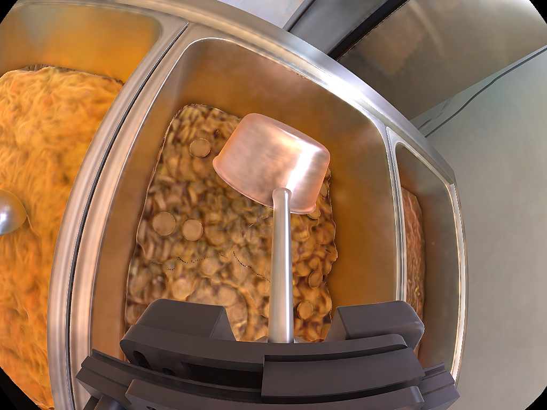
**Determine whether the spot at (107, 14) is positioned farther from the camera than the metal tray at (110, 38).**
No.

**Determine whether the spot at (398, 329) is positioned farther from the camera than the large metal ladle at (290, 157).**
No.

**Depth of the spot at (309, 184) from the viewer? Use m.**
~0.208m.

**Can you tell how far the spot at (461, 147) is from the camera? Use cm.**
~71.3cm.

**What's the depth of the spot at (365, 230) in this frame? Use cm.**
~30.8cm.

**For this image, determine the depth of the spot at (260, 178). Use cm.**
~19.4cm.

